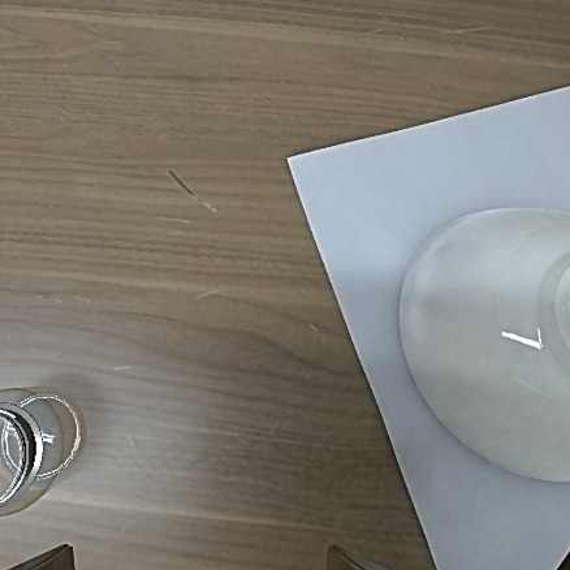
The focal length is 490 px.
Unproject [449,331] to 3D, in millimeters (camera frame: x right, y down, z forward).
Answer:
(72, 15, 257)

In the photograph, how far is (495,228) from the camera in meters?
0.27

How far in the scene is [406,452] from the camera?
0.28 metres

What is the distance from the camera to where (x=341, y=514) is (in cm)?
27.0

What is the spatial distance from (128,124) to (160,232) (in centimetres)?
7.4

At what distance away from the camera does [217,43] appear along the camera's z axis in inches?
11.75

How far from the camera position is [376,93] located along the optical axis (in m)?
0.31

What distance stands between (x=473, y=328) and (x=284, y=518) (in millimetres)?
128

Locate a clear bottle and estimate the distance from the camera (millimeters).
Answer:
(27,469), 183 millimeters

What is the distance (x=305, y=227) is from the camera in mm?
290

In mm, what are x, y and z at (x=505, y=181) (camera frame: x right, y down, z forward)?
(127, -70, 315)

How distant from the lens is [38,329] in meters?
0.25

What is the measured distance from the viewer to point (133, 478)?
0.831 ft
